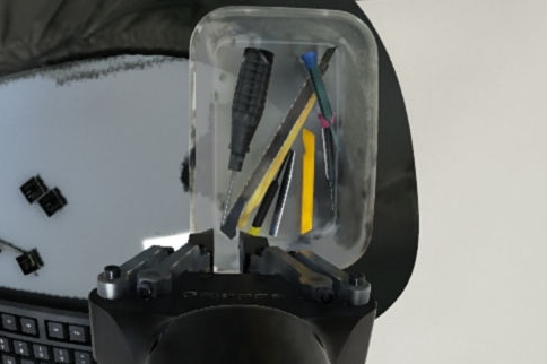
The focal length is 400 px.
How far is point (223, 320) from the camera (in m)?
0.09
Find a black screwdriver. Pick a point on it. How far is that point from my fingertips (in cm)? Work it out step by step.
Where the fingertips would meet: at (225, 233), depth ~ 23.5 cm
Black screwdriver: at (251, 91), depth ~ 26.0 cm
Forward = object depth - fingertip depth = 26.0 - 23.5 = 2.5 cm
Right of the fingertips ~ 1.6 cm
Down from the fingertips ~ -8.7 cm
Distance = sqrt(forward**2 + right**2 + down**2) = sqrt(2.5**2 + 1.6**2 + (-8.7)**2) = 9.2 cm
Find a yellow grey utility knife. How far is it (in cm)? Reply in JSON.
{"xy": [235, 215], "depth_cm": 28.0}
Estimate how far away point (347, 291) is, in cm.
11.7
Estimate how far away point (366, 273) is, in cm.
29.9
